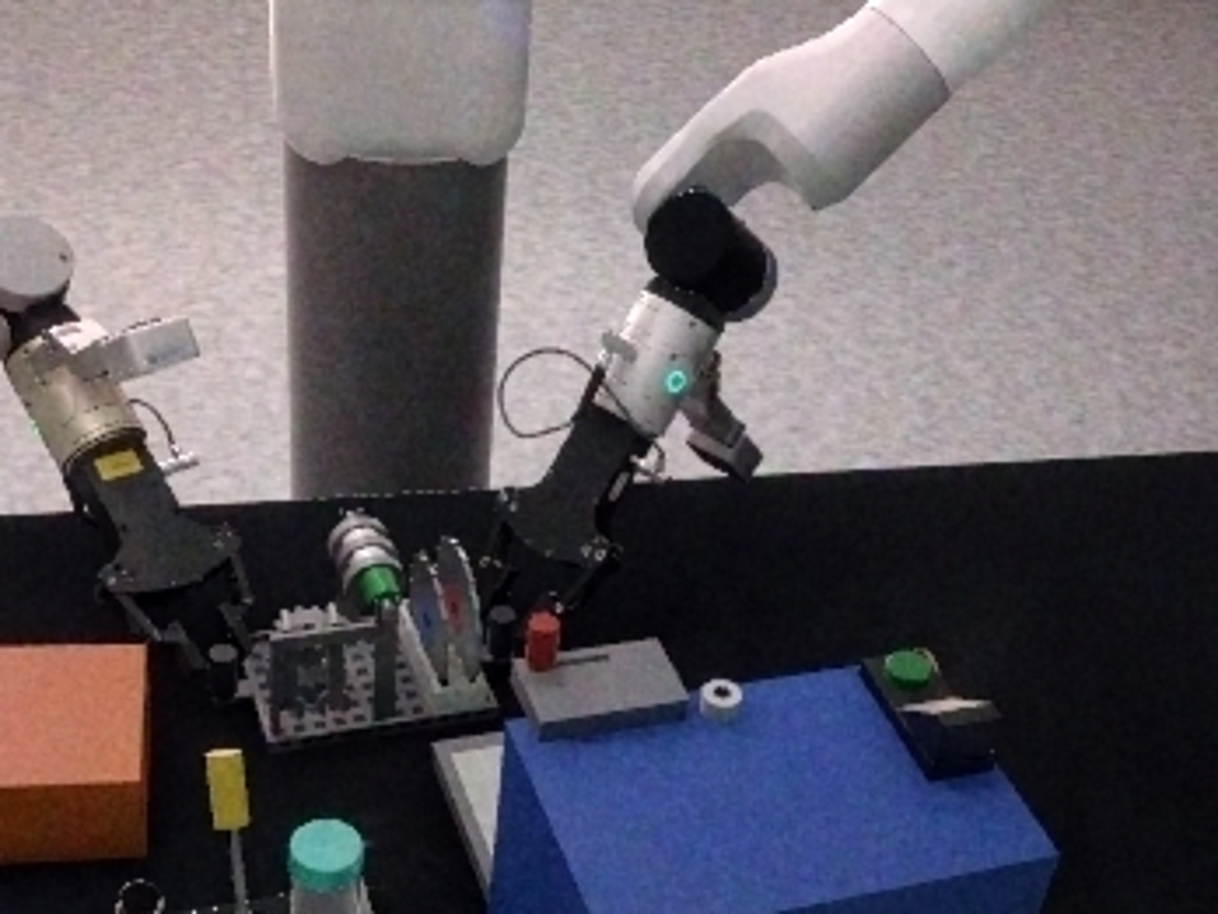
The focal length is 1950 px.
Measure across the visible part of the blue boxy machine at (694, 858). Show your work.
True size ≈ 27.6 cm
Edge pixels: (486, 910), (1011, 781)
Size in the image = √((1011 − 486)² + (910 − 781)²) = 541 px
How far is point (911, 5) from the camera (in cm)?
116.2
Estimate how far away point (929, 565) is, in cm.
138.2
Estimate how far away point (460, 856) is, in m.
1.103
